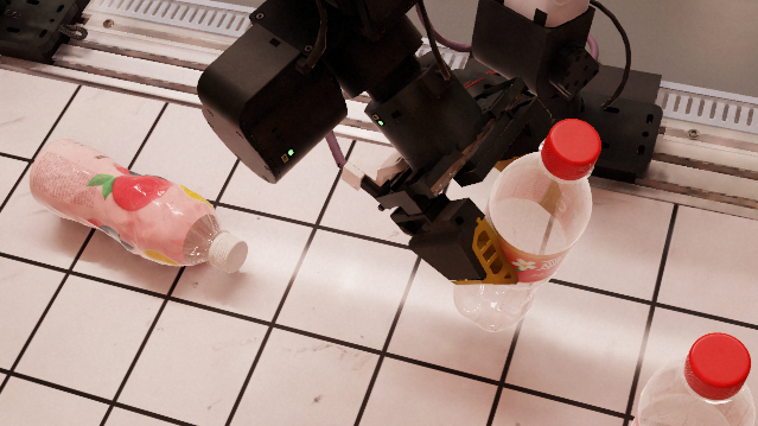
The span of the pink plastic bottle at [102, 195] from edge to edge is 6 centimeters.
Checking the clear plastic bottle at [535, 226] against the pink plastic bottle at [102, 195], the farther from the camera turns out to be the pink plastic bottle.
